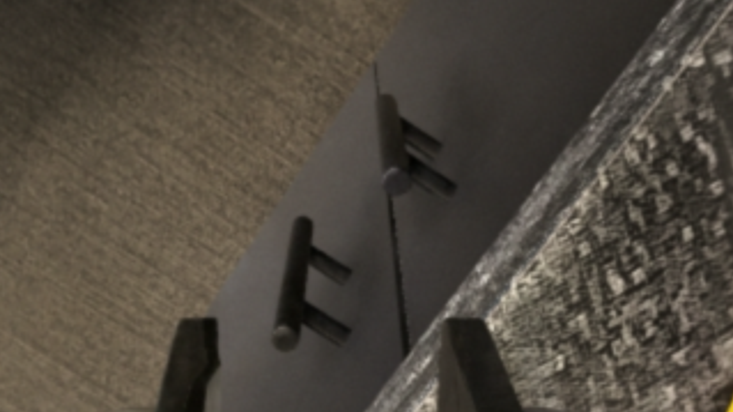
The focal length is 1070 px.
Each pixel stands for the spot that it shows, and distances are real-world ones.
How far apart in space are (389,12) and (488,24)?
525 millimetres

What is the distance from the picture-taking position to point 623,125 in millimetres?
278

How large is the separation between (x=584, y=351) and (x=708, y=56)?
0.270 feet

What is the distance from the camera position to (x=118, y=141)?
115.5 centimetres

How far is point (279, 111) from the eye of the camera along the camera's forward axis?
1146mm

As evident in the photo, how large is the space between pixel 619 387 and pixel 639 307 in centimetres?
2.4

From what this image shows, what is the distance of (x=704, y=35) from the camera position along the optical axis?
10.51 inches

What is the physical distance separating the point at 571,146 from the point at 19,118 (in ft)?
3.123

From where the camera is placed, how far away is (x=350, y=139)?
2.806 feet

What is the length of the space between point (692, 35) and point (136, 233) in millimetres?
976

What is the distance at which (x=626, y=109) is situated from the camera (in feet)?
0.930

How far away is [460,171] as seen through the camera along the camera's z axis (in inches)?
18.17

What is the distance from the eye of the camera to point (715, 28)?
0.873ft

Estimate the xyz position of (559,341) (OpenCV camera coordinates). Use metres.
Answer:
(0.051, 0.036, 0.289)

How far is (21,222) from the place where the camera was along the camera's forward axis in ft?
3.872

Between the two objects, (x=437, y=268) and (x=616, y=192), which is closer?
(x=616, y=192)

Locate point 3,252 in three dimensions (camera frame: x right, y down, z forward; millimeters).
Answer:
(-415, 52, 1190)

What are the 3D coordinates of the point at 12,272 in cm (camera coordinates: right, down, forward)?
(-40.7, 7.7, 119.7)

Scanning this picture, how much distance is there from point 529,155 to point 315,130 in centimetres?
77.8
